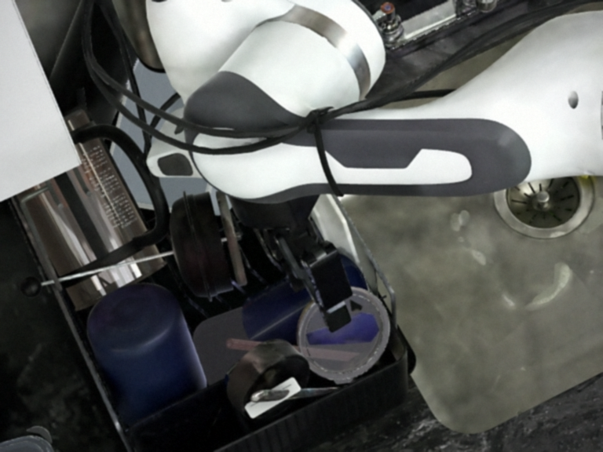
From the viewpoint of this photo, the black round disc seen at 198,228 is 157 cm away.
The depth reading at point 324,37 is 123 cm.
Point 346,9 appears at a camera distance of 125 cm.
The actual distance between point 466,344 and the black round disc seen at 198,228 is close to 45 cm.
